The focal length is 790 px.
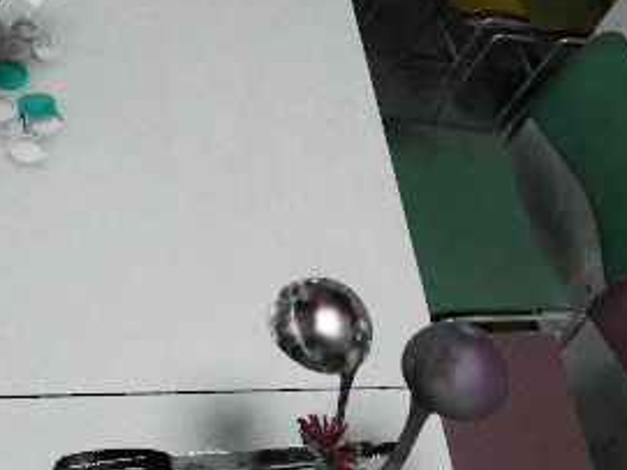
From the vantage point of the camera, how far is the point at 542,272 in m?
1.494

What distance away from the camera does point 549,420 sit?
4.277 ft

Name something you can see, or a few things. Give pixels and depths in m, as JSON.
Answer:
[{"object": "green chair", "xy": [463, 272], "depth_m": 1.409}, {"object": "dark ladle", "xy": [450, 350], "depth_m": 0.624}]

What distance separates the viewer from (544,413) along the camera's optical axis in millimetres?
1306

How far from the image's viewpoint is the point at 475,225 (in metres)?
1.507

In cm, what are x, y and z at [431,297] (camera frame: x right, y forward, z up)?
(21.0, 135.5, -10.8)

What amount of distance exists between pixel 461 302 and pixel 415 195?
0.782 feet

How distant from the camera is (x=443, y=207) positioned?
1.497 meters

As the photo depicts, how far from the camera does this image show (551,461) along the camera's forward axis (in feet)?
4.136

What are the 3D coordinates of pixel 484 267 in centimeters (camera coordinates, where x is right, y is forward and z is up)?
(32.4, 143.9, -6.0)

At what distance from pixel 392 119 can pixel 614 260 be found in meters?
0.512

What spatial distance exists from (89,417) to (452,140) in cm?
103.7

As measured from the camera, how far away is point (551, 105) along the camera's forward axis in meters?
1.592

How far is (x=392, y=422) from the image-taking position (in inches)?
34.20
